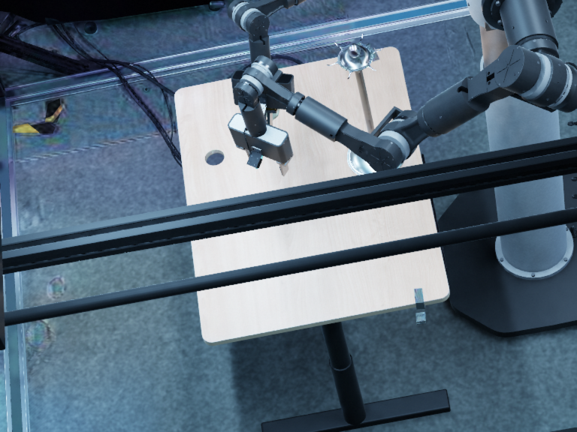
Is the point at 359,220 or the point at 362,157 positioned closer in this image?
the point at 362,157

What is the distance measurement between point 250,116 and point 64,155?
1.52 metres

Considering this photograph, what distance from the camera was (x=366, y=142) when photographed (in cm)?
414.6

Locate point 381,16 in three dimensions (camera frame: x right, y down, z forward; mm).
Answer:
(282, -609, 5752)

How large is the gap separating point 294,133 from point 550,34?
3.267ft

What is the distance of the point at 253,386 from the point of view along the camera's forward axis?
16.722ft

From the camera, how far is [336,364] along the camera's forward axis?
15.469ft

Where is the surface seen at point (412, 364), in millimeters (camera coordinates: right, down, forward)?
(331, 400, 5064)

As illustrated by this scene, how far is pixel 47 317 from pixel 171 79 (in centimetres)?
279.6

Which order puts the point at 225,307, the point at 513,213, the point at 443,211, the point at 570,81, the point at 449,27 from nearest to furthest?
the point at 570,81
the point at 225,307
the point at 513,213
the point at 443,211
the point at 449,27

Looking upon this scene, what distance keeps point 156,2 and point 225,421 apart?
1.44m

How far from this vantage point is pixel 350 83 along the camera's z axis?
4.87 m

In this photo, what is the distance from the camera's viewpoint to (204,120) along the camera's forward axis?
487.2cm

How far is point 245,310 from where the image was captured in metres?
4.52

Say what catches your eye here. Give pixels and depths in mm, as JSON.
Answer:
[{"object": "silver metal utensil stand", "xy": [349, 58], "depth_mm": 4401}]

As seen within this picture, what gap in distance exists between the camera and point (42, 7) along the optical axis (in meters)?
5.84

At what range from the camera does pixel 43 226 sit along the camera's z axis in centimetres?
551.2

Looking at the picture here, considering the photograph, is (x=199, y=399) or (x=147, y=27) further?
(x=147, y=27)
